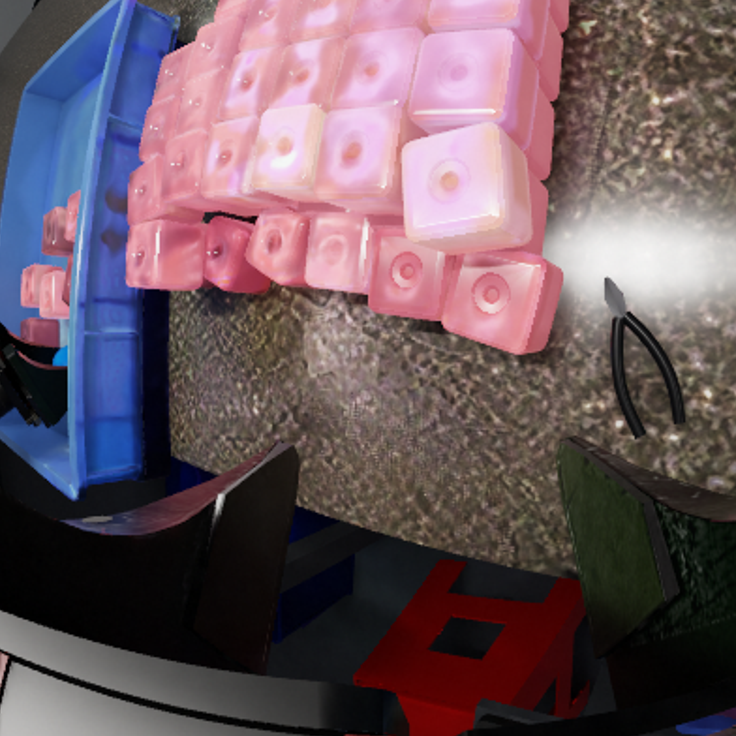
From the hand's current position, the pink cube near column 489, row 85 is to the right.
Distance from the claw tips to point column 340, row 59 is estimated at 0.249 m.
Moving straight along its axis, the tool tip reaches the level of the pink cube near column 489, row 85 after 0.169 m.
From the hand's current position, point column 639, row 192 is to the right.
